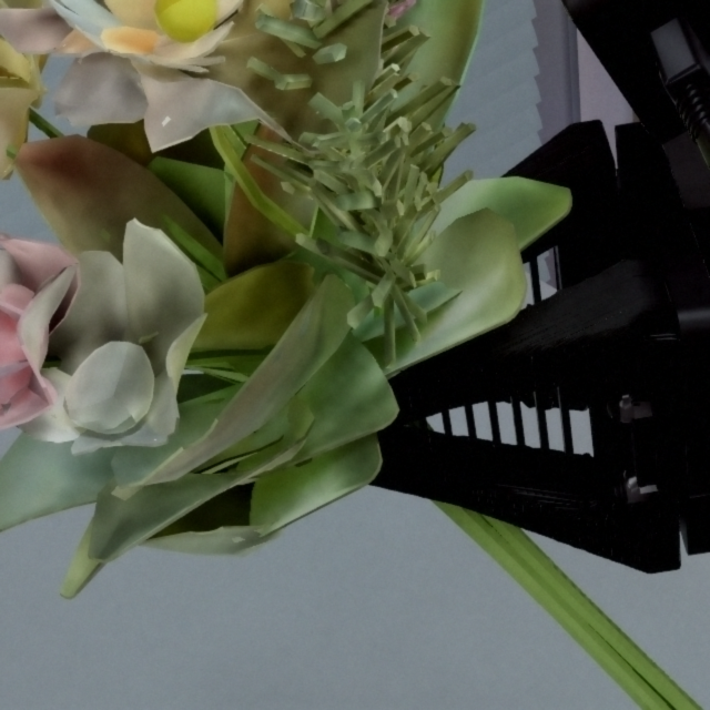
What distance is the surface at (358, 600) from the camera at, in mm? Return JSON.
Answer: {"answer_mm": 991}
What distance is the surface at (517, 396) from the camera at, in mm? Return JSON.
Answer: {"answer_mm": 395}
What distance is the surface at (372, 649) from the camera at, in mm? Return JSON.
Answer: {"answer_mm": 964}
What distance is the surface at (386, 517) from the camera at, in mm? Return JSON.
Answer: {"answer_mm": 1036}
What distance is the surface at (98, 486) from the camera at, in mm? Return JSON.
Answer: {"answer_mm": 401}
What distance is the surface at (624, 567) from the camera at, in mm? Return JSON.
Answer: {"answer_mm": 987}
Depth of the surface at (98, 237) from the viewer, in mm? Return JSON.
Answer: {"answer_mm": 377}
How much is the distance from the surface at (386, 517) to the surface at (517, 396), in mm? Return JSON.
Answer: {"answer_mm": 645}
